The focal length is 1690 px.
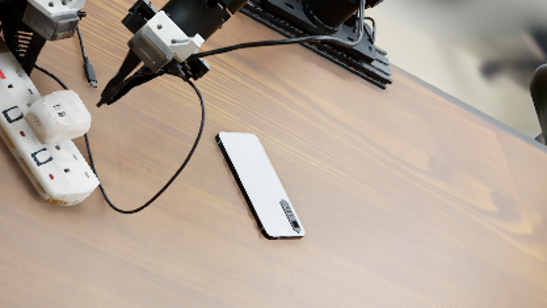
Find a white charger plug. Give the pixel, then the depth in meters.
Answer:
(49, 117), 1.706 meters

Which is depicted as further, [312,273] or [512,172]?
[512,172]

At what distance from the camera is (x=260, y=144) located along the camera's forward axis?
6.661 feet

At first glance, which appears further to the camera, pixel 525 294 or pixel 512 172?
pixel 512 172

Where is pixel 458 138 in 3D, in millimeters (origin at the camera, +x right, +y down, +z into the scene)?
(262, -22, 2397)

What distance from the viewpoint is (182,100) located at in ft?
6.53

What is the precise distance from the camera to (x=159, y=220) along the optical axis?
1.82 meters

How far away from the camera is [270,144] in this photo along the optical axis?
206.1cm

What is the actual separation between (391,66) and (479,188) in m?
0.21

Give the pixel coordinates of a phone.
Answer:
(248, 169)

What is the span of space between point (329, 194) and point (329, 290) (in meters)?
0.16

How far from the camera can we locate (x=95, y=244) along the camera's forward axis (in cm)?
172.9

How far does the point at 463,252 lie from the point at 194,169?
1.518 ft

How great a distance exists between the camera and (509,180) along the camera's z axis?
95.50 inches

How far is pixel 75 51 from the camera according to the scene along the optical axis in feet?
6.25

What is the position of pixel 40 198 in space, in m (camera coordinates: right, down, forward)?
(-0.237, 0.045, 1.714)

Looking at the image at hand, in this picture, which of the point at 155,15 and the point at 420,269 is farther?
the point at 420,269

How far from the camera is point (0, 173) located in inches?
66.78

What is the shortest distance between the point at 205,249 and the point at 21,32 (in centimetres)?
31.3

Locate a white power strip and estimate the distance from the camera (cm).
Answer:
(13,93), 174.1 cm
